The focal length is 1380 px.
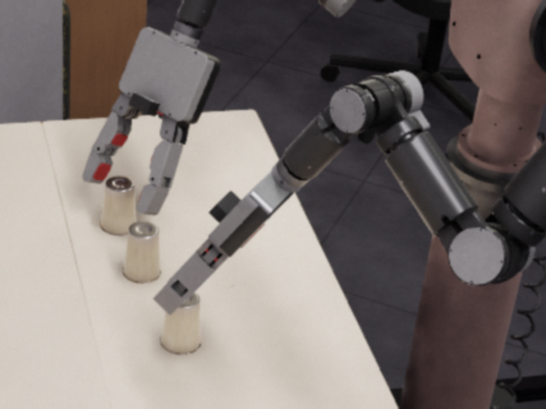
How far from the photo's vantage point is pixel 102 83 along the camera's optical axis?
340.9 cm

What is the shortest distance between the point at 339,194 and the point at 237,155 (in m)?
1.35

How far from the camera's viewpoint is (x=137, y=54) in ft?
7.25

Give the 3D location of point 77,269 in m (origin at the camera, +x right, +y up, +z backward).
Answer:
(-0.305, -0.101, -2.159)

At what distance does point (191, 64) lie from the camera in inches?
84.85

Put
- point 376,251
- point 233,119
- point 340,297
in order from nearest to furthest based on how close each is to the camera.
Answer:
point 340,297, point 233,119, point 376,251

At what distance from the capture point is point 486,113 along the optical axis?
209.5cm

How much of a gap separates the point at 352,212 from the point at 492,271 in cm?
206.0

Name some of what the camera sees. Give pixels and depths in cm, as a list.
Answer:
- silver cup (140, 235): 210.6 cm

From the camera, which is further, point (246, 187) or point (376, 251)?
point (376, 251)

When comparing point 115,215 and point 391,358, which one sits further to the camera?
point 391,358

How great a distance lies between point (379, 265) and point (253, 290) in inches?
56.09

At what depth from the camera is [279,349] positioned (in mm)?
2044

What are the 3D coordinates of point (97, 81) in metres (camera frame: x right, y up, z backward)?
(-0.431, 0.304, -3.402)

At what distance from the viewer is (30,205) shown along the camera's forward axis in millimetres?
2289

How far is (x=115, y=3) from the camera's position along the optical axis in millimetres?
3293

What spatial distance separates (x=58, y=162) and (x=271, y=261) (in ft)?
1.45

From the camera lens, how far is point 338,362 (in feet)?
6.67
